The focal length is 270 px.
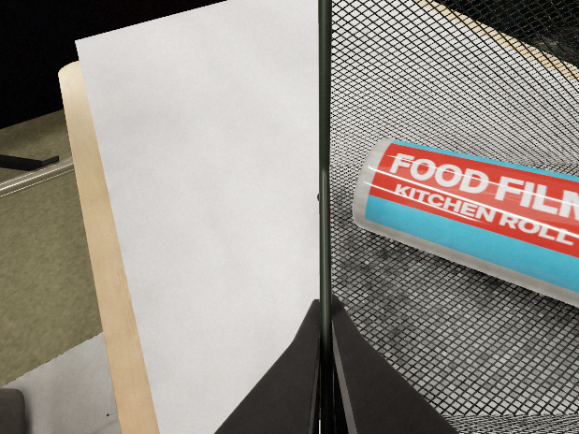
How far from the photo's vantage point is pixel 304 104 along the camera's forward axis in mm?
300

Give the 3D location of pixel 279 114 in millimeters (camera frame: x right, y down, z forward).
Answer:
(-9, -114, 295)

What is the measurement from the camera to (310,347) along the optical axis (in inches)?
2.88

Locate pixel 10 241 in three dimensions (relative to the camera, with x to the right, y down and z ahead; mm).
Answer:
(-954, 84, 1033)

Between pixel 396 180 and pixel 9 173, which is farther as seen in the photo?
pixel 9 173

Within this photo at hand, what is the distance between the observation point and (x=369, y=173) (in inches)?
5.40

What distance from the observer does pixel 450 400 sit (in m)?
0.15

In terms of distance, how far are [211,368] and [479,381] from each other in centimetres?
16.1

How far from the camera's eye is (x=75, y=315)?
0.86 metres

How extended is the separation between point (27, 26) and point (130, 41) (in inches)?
36.29

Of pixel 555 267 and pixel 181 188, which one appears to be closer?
pixel 555 267

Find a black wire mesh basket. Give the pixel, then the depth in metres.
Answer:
(324, 297), 0.085 metres

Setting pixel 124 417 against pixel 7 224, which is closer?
pixel 124 417

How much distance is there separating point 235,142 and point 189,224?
0.325ft

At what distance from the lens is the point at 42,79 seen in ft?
3.64

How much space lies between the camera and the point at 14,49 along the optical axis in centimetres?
100.7

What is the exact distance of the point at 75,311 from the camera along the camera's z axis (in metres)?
0.87

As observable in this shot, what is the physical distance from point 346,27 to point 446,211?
0.39 metres
